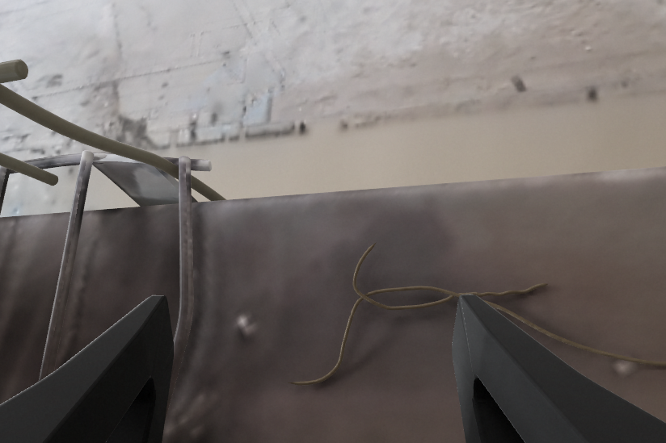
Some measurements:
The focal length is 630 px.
After a 0.05 metres push forward along its pointing axis, is the end effector still shy of the tangled wire located at (x=427, y=305)? Write 1 for yes and 0 for no. -> 1
What's the straight-line gap from fingertip to the wire cage located at (x=151, y=171) (m)? -> 0.206 metres.
For pixel (x=41, y=116), what's the left/right correction for the gripper (m)? -> Left 0.095 metres.
Tell me the distance from the viewpoint to pixel (x=366, y=299). Answer in m. -> 0.252 metres.
With 0.3 metres more along my pointing direction, would I still be short of pixel (x=41, y=116)? Write 1 for yes and 0 for no. -> 0
Sideways adjustment for the tangled wire located at (x=427, y=305) (m)? -> Right 0.047 metres.
With a tolerance of 0.05 metres, is the gripper pointed at pixel (x=366, y=299)? Write 1 for yes and 0 for no. -> 0
